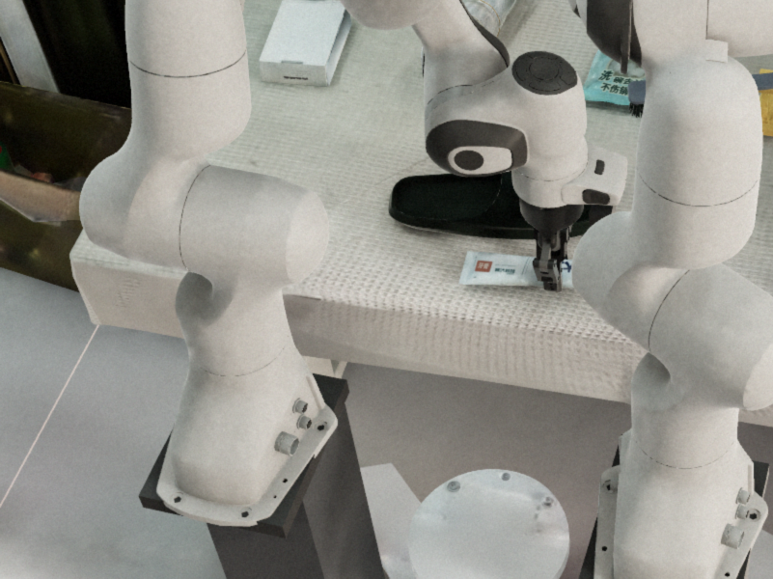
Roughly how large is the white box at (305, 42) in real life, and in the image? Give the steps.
True span ≈ 10.2 cm
Edges: (270, 30), (339, 55)
Span in pixels = √((339 - 270)² + (55 - 30)²) = 73 px
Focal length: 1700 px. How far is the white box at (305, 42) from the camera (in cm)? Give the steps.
Distance from the camera = focal length · true span / span in pixels = 1700 · 10.2 / 73 = 237.5 cm
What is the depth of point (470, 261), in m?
2.115
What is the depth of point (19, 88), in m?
2.983
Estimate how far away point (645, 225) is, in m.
1.507
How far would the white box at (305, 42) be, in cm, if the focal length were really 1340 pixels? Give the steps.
Distance from the camera = focal length · true span / span in pixels = 1340 · 10.2 / 73 = 187.2 cm
